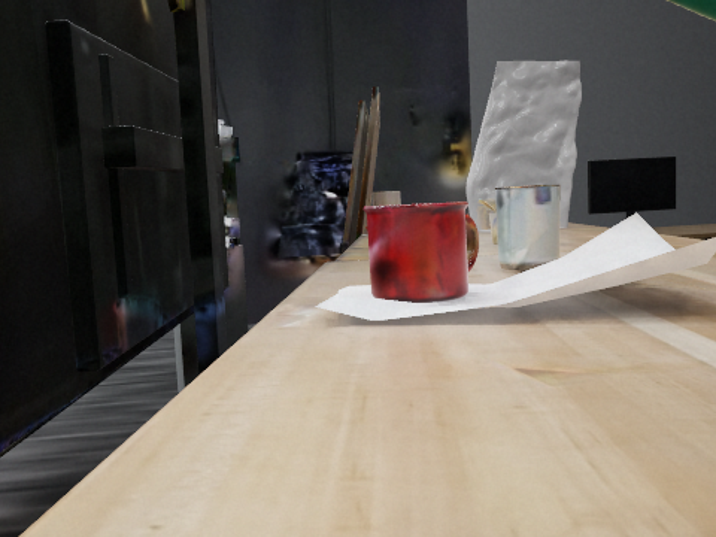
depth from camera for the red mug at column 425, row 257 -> The camera is 54.6 centimeters from the red mug at column 425, row 257.
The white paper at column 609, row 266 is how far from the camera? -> It's roughly 60.1 centimeters from the lens.
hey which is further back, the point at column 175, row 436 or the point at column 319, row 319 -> the point at column 319, row 319
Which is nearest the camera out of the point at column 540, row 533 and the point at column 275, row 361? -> That would be the point at column 540, row 533.
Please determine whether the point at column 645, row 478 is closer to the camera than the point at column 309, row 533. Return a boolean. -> False
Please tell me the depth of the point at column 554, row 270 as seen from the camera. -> The camera is 63.7 centimeters from the point at column 554, row 270.
